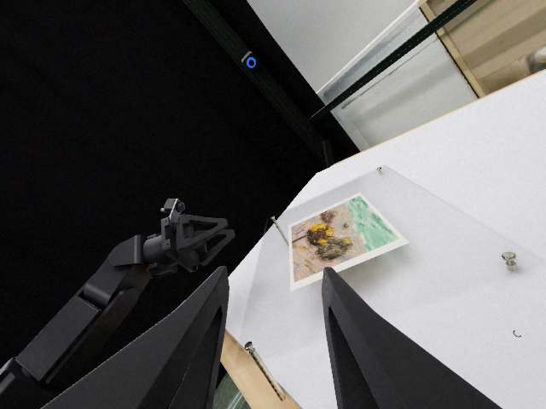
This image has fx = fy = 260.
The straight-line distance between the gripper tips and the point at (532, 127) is 356mm.
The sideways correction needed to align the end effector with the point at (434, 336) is 118mm right.
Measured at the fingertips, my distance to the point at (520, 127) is 365mm.
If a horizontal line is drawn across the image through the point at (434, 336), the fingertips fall above it.
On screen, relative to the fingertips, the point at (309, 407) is lower.
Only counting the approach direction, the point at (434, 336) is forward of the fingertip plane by 44mm.
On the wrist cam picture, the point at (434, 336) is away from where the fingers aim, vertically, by 103mm down.
